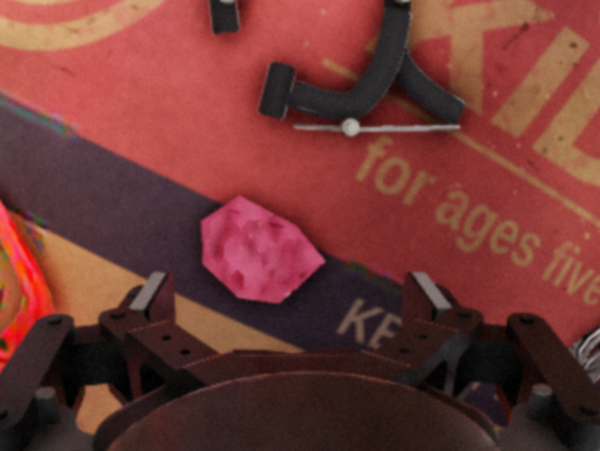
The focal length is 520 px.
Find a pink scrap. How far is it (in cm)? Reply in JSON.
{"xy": [273, 251], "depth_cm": 24.9}
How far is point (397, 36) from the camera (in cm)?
22.1
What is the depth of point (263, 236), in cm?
24.7
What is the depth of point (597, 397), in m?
0.096
